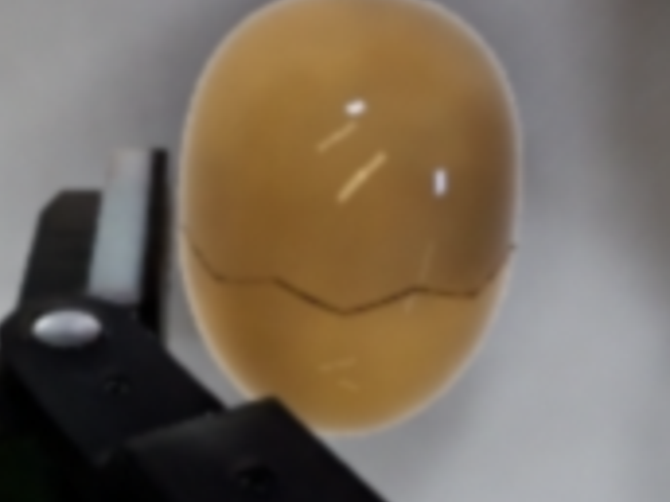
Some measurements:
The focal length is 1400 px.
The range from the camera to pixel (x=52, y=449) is 10.5 cm.
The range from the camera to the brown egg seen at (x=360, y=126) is 16.2 cm.
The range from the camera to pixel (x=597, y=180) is 21.5 cm.
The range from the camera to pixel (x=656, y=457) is 24.0 cm.
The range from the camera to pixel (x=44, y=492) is 11.4 cm.
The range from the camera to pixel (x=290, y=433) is 9.5 cm.
